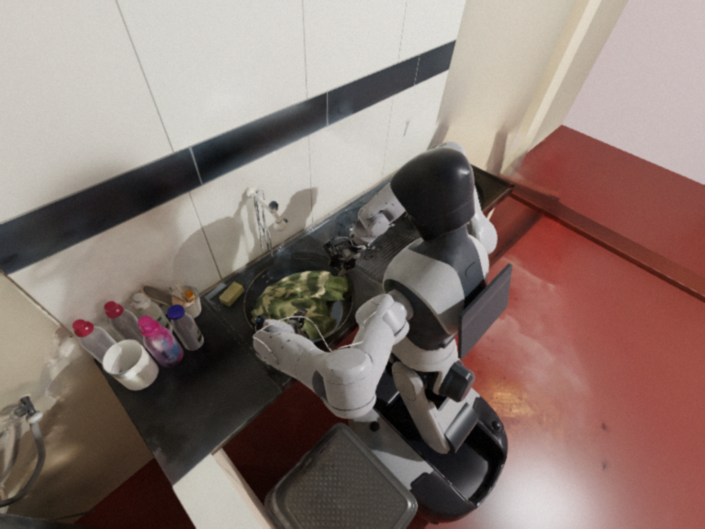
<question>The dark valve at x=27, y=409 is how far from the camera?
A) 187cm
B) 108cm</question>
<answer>B)</answer>
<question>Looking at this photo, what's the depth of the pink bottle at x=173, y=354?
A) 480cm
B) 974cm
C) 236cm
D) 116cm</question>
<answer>D)</answer>
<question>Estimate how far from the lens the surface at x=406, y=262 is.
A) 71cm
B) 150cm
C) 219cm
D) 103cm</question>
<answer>D)</answer>
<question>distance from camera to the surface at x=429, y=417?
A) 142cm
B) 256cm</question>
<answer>A)</answer>
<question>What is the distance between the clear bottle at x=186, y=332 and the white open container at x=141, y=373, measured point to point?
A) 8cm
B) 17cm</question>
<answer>B)</answer>
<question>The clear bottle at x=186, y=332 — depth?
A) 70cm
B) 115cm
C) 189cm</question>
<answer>B)</answer>
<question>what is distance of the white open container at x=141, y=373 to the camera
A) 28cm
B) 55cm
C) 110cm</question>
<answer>C)</answer>
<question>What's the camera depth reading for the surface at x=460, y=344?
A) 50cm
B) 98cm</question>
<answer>B)</answer>
